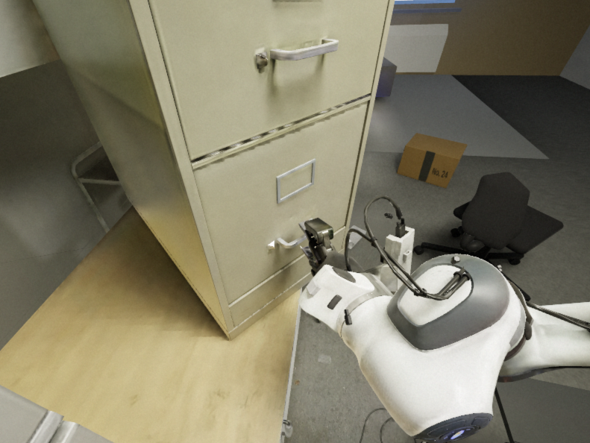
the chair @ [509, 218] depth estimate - 1434 millimeters
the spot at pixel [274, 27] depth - 310 millimeters
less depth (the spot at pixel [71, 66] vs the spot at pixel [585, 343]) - The spot at pixel [585, 343]
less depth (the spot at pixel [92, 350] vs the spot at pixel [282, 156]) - The spot at pixel [282, 156]
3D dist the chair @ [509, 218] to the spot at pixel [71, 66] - 1782 millimeters
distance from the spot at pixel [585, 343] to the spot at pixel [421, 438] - 189 millimeters
